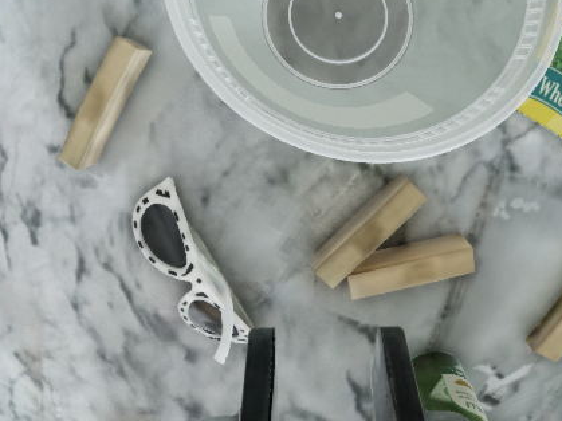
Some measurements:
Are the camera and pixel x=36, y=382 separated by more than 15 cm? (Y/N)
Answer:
Y
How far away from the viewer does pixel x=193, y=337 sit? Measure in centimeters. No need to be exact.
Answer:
Roughly 30 cm from the viewpoint.
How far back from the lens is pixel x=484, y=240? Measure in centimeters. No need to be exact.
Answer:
Its depth is about 27 cm.
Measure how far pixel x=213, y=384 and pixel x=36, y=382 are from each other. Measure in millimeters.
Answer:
My estimate is 155 mm.
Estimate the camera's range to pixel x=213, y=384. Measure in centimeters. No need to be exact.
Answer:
31 cm.
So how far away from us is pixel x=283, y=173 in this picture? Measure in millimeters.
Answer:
The depth is 264 mm.
